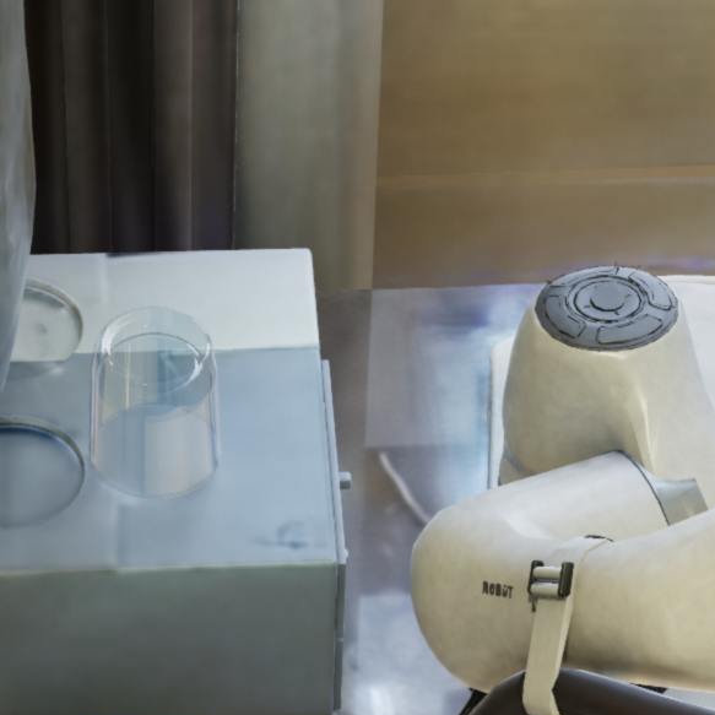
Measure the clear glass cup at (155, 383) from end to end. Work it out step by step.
Physical size ≈ 10.5 cm
Endpoints: (155, 306), (155, 499)
Size in the image = 499 - 306 = 193 px
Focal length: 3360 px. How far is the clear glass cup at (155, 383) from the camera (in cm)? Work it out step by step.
Depth = focal length · physical size / size in the image = 3360 · 10.5 / 193 = 182.8 cm
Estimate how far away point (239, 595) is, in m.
1.825
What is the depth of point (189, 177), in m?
2.186
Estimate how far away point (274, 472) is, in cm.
185.6
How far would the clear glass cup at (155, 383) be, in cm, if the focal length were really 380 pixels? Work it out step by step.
Depth = focal length · physical size / size in the image = 380 · 10.5 / 193 = 20.7 cm
